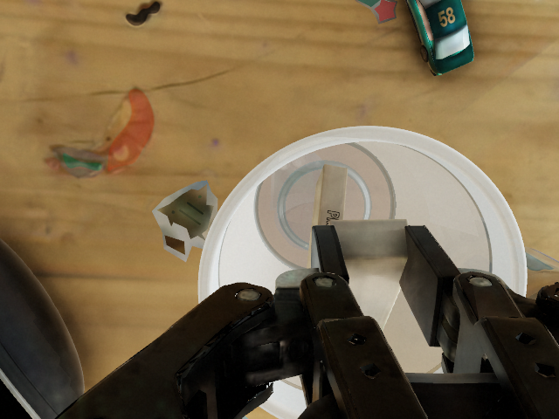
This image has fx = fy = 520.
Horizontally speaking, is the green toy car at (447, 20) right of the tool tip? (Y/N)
Y

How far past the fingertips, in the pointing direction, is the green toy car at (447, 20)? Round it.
Roughly 14 cm ahead of the tips.

